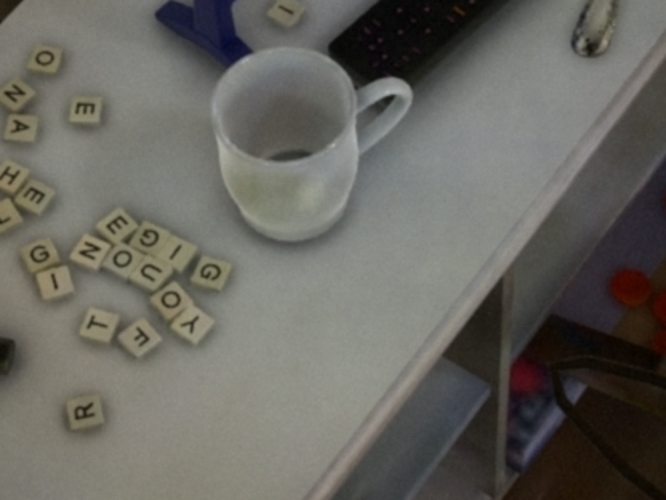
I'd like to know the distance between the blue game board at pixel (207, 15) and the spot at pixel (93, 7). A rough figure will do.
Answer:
0.1 m or so.
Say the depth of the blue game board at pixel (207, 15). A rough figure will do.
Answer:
1.3 m.
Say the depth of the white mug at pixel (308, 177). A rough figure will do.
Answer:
I'd say 1.2 m.
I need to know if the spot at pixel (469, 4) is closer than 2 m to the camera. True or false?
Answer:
True.
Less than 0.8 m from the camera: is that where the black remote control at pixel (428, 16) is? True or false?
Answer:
False.
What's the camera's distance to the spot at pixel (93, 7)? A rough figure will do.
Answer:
About 1.4 m from the camera.
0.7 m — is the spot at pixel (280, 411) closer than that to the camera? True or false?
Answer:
False.
